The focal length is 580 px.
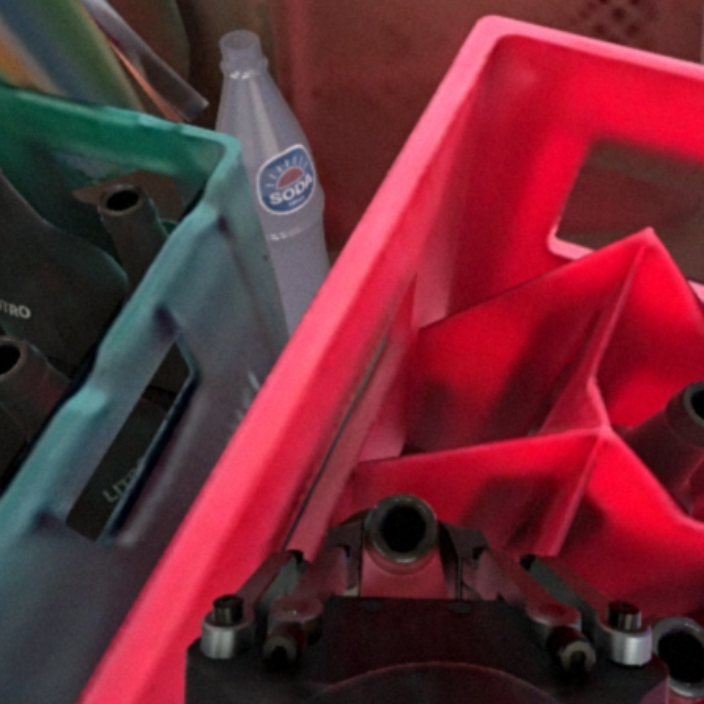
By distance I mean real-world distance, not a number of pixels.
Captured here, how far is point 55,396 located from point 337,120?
404 mm

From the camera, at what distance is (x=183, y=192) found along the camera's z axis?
1.204ft

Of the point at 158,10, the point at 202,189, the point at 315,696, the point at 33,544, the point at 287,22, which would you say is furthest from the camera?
the point at 287,22

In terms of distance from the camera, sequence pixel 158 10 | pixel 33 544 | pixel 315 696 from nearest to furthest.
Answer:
pixel 315 696, pixel 33 544, pixel 158 10

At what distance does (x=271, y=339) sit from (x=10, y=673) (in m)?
0.251

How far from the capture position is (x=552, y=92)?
0.307 metres

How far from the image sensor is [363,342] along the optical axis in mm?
238

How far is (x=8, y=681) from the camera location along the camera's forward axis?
0.245 meters

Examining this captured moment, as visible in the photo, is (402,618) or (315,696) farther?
(402,618)

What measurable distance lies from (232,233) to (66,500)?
15.9 centimetres

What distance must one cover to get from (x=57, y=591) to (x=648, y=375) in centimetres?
30.8

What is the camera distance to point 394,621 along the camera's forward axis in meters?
0.126

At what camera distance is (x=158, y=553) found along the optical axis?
35.0cm

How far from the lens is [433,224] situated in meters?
0.297

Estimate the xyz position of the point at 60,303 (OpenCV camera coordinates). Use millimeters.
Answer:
(-193, -33, 398)

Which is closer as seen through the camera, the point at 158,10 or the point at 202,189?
the point at 202,189

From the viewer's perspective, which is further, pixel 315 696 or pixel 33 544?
pixel 33 544

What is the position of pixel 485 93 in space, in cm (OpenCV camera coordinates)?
(7.3, -14.0, 30.9)

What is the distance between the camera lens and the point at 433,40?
0.557 metres

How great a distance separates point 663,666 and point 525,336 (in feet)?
0.775

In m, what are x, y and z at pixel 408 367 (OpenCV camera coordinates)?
(0.039, 0.010, 0.393)

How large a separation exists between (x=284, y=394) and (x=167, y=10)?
377 mm

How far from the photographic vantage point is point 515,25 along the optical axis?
0.297 m
